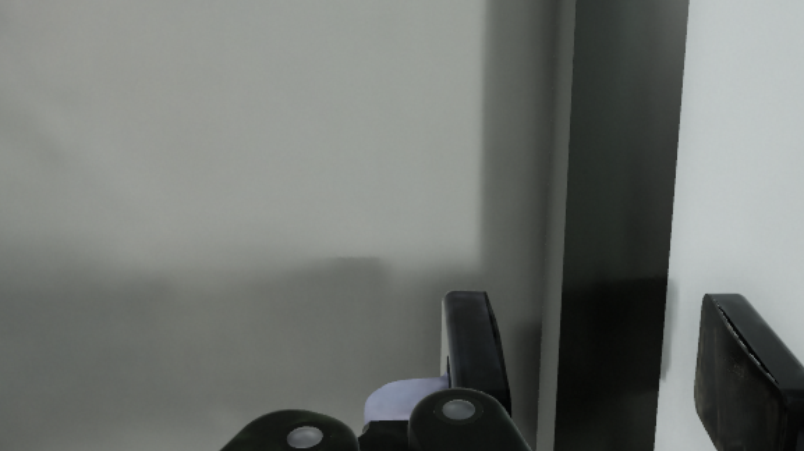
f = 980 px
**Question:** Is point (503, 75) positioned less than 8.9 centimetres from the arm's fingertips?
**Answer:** Yes.

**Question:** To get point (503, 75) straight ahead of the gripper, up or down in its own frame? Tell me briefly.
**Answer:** Move up.

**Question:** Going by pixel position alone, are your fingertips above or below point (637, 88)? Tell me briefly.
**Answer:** In the shot, the fingertips are below point (637, 88).

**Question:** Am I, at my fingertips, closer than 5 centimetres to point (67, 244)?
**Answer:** No.

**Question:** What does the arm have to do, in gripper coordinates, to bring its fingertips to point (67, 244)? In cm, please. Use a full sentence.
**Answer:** You'd move 9.3 centimetres to the left, 1.2 centimetres up and 1.7 centimetres forward.

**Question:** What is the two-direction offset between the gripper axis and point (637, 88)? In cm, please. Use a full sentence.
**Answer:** The planar move that aligns the end effector with point (637, 88) is 0.7 centimetres to the right and 4.3 centimetres up.

